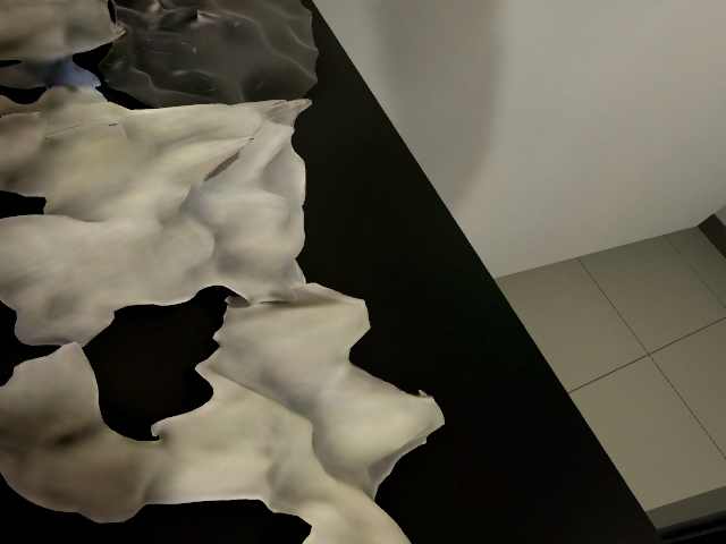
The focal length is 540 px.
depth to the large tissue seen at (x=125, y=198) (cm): 12.9
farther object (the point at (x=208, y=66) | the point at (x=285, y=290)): point at (x=208, y=66)
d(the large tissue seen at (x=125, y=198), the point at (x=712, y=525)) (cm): 52.4
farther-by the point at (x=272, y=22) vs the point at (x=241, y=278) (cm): 9.1
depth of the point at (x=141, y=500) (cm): 10.5
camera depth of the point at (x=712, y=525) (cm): 44.7
